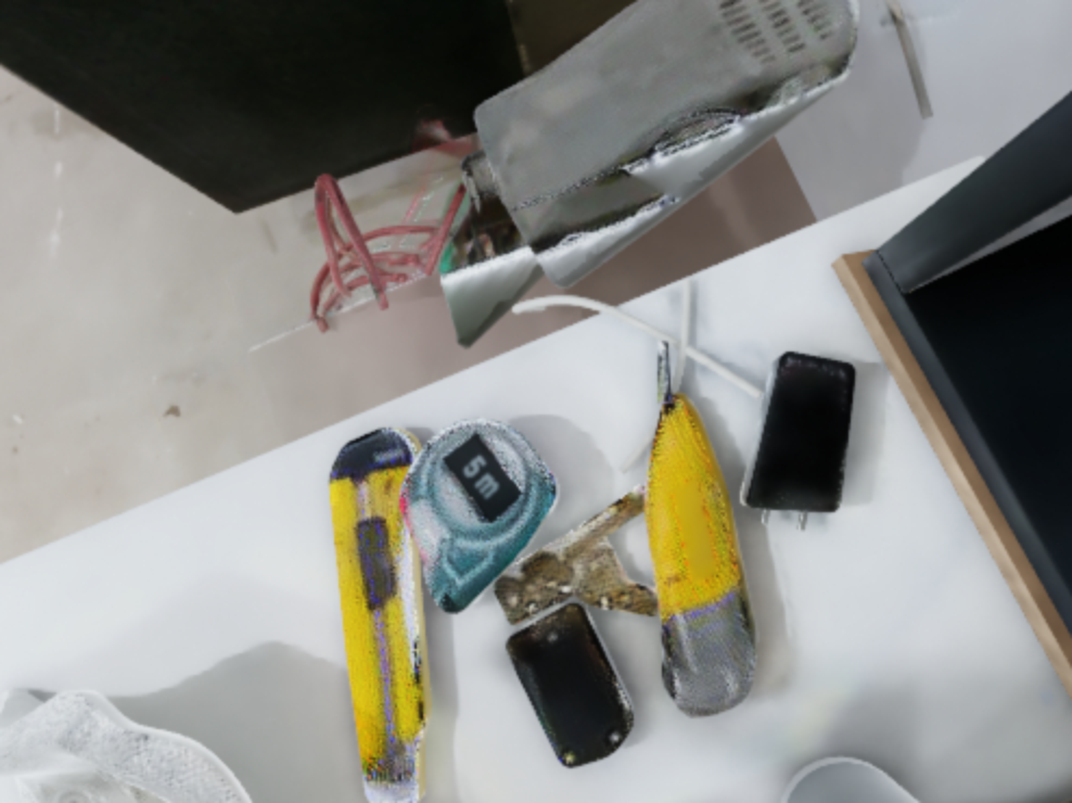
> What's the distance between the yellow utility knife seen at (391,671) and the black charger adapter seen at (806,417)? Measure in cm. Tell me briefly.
My estimate is 19.5cm.
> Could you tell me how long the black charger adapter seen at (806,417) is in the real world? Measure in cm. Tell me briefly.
It comes to about 6.1cm.
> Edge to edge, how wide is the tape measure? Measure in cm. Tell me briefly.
Probably around 6.2cm.
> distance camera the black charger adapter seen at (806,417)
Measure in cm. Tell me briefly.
Roughly 26.9cm from the viewpoint.
